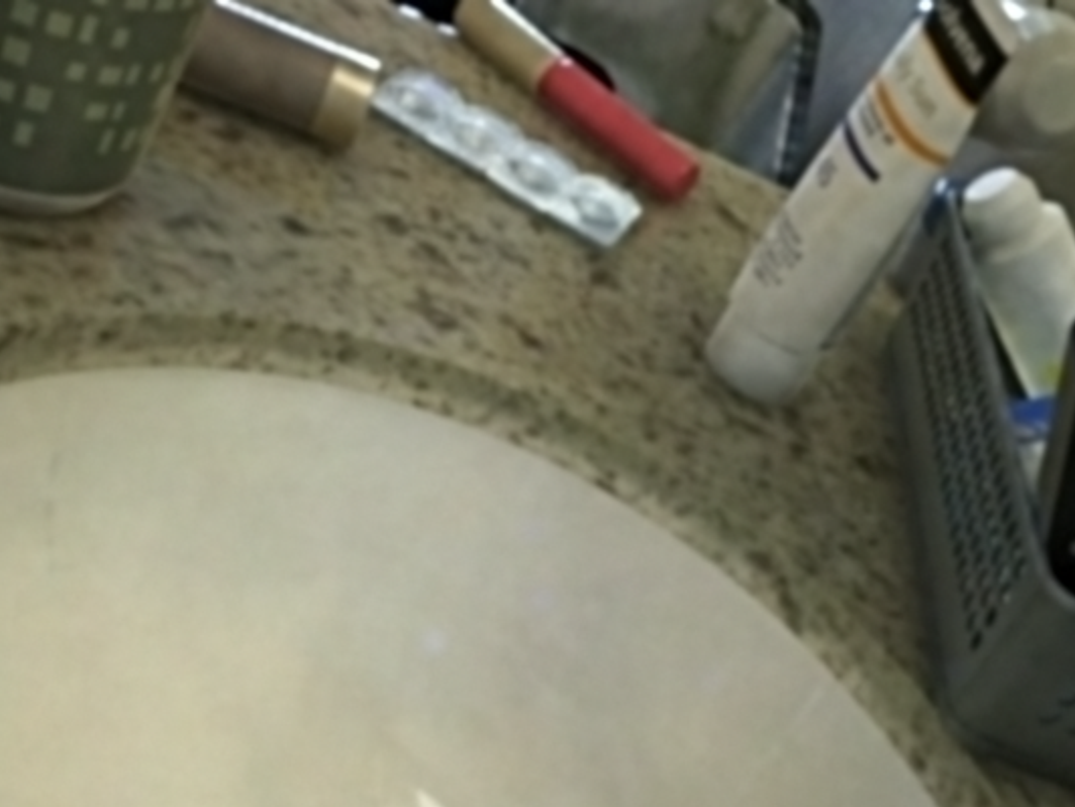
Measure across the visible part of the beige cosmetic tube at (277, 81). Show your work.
Actual span ≈ 2.7 cm
Edge pixels: (265, 113), (298, 32)
Span in pixels = √((298 − 265)² + (113 − 32)²) = 87 px
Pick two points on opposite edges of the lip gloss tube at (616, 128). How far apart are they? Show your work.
Actual span ≈ 7.2 cm
Edge pixels: (544, 71), (690, 188)
Span in pixels = √((690 − 544)² + (188 − 71)²) = 187 px
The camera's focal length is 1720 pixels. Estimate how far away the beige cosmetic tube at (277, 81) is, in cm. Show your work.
Depth = focal length × actual span ÷ span in pixels = 1720 × 2.7 ÷ 87 = 53.4 cm
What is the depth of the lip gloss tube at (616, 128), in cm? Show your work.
Depth = focal length × actual span ÷ span in pixels = 1720 × 7.2 ÷ 187 = 66.2 cm
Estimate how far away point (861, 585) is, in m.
0.502
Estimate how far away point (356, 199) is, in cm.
53.7
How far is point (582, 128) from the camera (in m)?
0.640
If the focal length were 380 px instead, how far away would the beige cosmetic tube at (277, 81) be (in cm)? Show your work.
Depth = focal length × actual span ÷ span in pixels = 380 × 2.7 ÷ 87 = 11.8 cm
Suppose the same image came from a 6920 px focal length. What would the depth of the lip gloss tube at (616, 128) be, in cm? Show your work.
Depth = focal length × actual span ÷ span in pixels = 6920 × 7.2 ÷ 187 = 266.4 cm
